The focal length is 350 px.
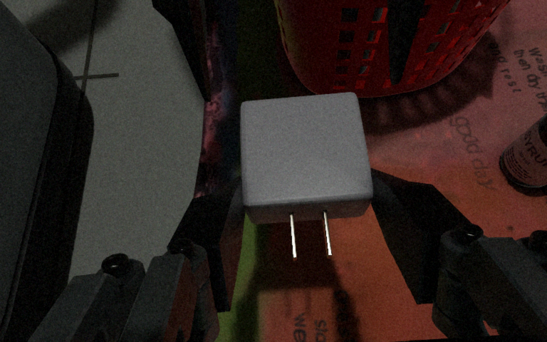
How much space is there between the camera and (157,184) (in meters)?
0.553

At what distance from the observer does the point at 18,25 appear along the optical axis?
1.491 feet

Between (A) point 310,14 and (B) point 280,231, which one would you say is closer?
(A) point 310,14

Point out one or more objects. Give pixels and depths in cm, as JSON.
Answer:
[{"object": "small white box", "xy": [287, 164], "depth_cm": 12.7}]

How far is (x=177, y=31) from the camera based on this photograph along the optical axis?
4.69 inches

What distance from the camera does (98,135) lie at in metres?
0.594

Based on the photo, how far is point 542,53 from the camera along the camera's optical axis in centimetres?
29.2

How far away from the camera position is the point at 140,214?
53.5cm

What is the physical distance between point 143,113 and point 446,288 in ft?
2.000

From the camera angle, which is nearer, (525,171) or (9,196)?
(525,171)

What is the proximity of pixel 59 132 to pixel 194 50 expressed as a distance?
1.487 feet

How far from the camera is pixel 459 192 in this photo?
0.249 m

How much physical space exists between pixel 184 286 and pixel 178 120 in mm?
569

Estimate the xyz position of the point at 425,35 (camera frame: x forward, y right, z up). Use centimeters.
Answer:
(21.4, 9.4, 8.3)

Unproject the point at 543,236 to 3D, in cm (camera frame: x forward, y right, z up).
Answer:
(6.8, 5.3, -1.3)

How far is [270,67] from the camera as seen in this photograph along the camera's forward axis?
0.306 metres

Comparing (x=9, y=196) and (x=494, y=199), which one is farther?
(x=9, y=196)

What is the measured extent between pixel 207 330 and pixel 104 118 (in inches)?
24.16
